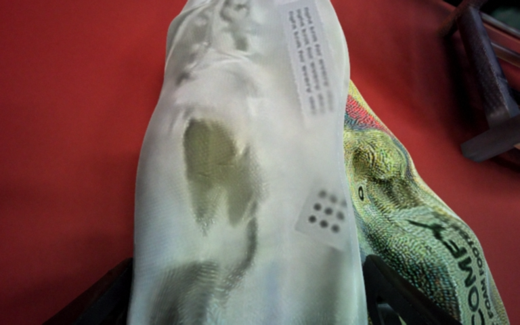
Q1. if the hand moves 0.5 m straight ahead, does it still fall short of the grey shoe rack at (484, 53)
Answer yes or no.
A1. No.

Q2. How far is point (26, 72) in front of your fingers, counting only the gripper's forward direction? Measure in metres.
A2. 0.091 m.

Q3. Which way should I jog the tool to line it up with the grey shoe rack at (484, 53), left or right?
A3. Right.

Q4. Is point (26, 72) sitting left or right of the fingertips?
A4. Left.

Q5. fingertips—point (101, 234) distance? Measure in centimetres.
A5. 7.7 cm.

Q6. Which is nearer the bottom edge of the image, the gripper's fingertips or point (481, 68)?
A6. The gripper's fingertips.

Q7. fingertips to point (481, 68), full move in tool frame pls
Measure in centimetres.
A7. Right by 22.6 cm, up by 4.9 cm and forward by 17.9 cm.

